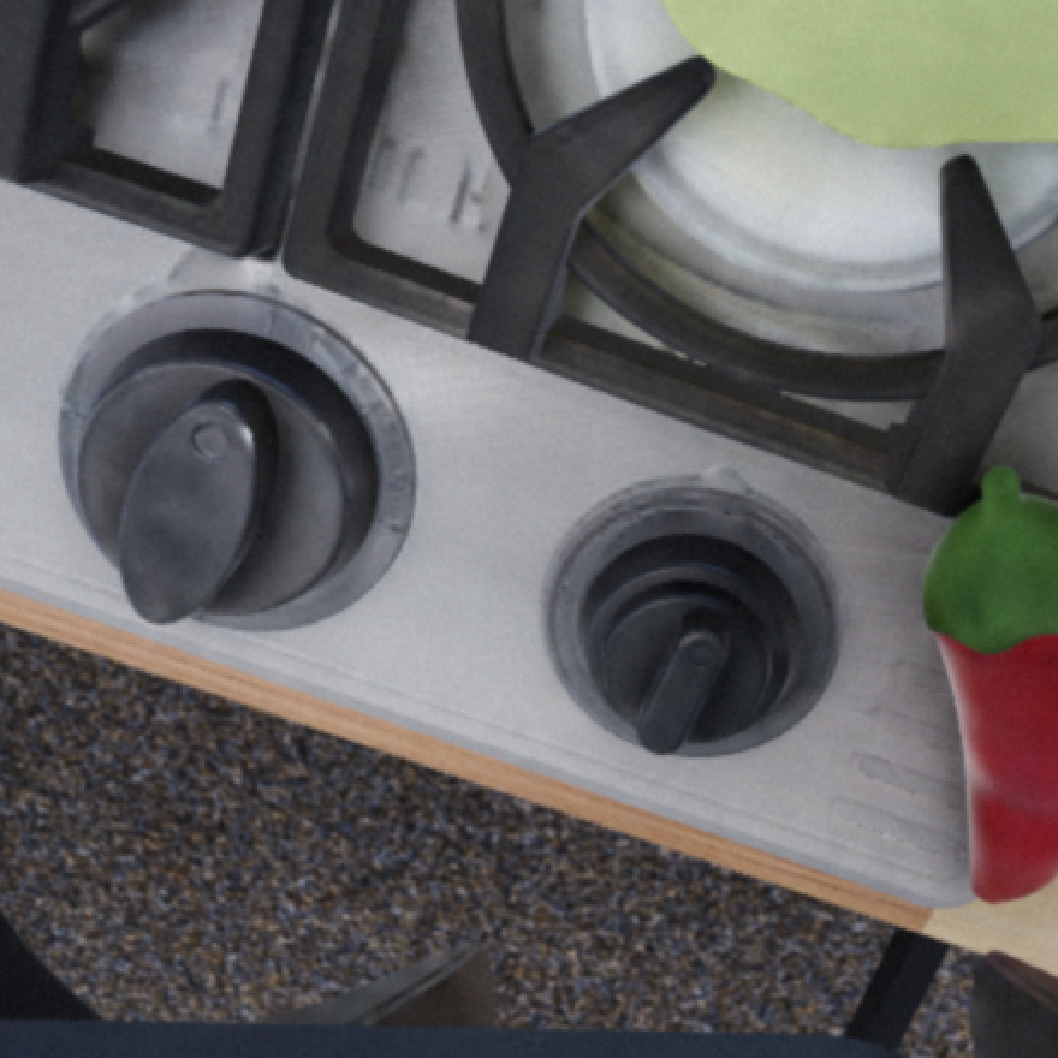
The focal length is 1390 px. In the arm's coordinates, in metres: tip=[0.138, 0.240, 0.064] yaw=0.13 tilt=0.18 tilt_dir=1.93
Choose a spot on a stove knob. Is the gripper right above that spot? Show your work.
Stove knob: at (203, 455)
Where the gripper would land: (745, 700)
Gap right in the picture ≈ -0.079 m
Gap up in the picture ≈ 0.043 m
Picture right, in the arm's axes = (cos(yaw), sin(yaw)) = (cos(0.13), sin(0.13)) = (0.992, 0.130)
Picture up, in the arm's axes = (-sin(yaw), cos(yaw)) = (-0.130, 0.992)
Move = gap right * picture right + gap up * picture up = -0.079 * (0.992, 0.130) + 0.043 * (-0.130, 0.992) = (-0.084, 0.032) m
Target = tip + move = (0.138, 0.240) + (-0.084, 0.032) = (0.054, 0.272) m
Distance to move = sqrt((-0.084)^2 + 0.032^2) = 0.090 m
Lined up (within 0.02 m)? 0.090 >= 0.02, so no
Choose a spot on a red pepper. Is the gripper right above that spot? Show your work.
Red pepper: at (1011, 674)
Where the gripper would land: (745, 700)
Gap right in the picture ≈ 0.038 m
Gap up in the picture ≈ 0.017 m
Picture right, in the arm's axes = (cos(yaw), sin(yaw)) = (cos(0.13), sin(0.13)) = (0.992, 0.130)
Picture up, in the arm's axes = (-sin(yaw), cos(yaw)) = (-0.130, 0.992)
Move = gap right * picture right + gap up * picture up = 0.038 * (0.992, 0.130) + 0.017 * (-0.130, 0.992) = (0.035, 0.022) m
Target = tip + move = (0.138, 0.240) + (0.035, 0.022) = (0.173, 0.262) m
Distance to move = sqrt(0.035^2 + 0.022^2) = 0.041 m
Lined up (within 0.02 m)? 0.041 >= 0.02, so no
